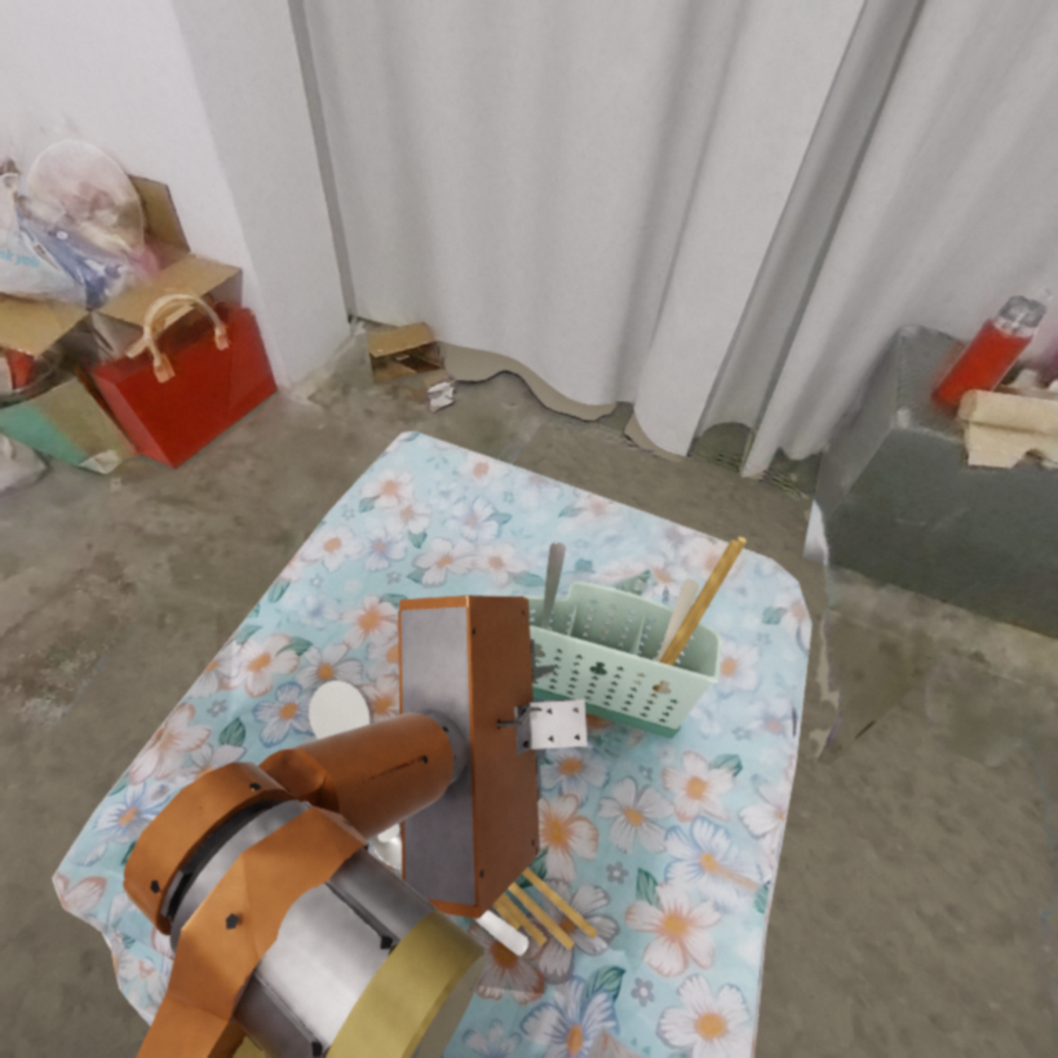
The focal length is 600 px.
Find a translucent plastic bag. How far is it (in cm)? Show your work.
Pixel: (62, 183)
Edges: (78, 224), (117, 165)
Size in pixels = √((117 − 78)² + (224 − 165)²) = 71 px
Actual size ≈ 15.7 cm
Depth = focal length × actual size / size in pixels = 600 × 15.7 / 71 = 132.7 cm
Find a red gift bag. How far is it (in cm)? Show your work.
Pixel: (181, 374)
Edges: (118, 421), (254, 316)
Size in pixels = √((254 − 118)² + (421 − 316)²) = 172 px
Actual size ≈ 40.7 cm
Depth = focal length × actual size / size in pixels = 600 × 40.7 / 172 = 142.0 cm
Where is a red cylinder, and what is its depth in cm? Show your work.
Pixel: (1025, 317)
Edges: (974, 336), (1011, 366)
Size in pixels = √((1011 − 974)² + (366 − 336)²) = 48 px
Actual size ≈ 8.2 cm
Depth = focal length × actual size / size in pixels = 600 × 8.2 / 48 = 102.5 cm
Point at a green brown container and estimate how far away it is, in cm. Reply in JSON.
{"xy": [76, 438], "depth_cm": 139.2}
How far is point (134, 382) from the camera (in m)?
1.313
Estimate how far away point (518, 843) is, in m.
0.337
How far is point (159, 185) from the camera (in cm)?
133.7
